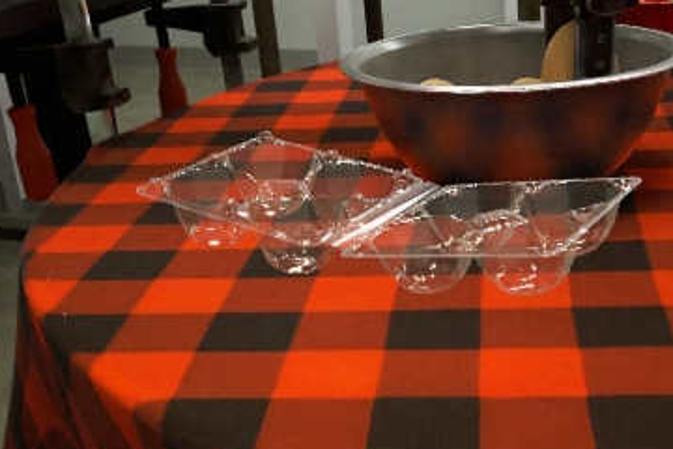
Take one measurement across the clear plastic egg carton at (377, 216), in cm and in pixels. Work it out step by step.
Physical size ≈ 22.4 cm
Edge pixels: (140, 187), (599, 244)
Size in the image = √((599 − 140)² + (244 − 187)²) = 463 px
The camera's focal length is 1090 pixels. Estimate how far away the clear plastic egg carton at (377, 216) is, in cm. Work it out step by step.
Distance from the camera = focal length × physical size / size in the image = 1090 × 22.4 / 463 = 52.7 cm
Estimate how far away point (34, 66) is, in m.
0.800
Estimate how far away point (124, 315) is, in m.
0.500
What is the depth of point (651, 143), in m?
0.702
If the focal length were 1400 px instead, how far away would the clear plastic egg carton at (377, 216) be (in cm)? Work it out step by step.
Distance from the camera = focal length × physical size / size in the image = 1400 × 22.4 / 463 = 67.7 cm
